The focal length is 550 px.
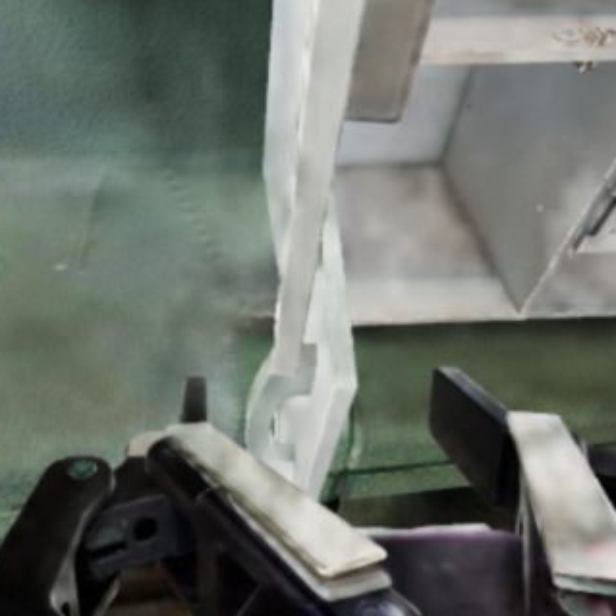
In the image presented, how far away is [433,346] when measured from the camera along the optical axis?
63.5 centimetres

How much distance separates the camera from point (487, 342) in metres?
0.649

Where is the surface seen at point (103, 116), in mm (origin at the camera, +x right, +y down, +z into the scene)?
(-306, -285, 749)

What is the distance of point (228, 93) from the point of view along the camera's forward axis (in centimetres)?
78.4

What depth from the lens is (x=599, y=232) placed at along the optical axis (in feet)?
1.732

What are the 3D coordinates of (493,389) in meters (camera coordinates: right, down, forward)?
(0.181, 0.079, 0.605)

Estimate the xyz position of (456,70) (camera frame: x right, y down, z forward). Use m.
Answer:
(0.174, -0.295, 0.688)

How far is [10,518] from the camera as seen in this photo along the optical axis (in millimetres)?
532

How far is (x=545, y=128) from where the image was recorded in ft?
1.833

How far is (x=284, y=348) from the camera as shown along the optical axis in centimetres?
18.9

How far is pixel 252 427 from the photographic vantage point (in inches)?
11.31

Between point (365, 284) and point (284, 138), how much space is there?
188mm

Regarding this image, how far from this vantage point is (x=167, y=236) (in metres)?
0.705

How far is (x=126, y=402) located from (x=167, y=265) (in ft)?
0.671
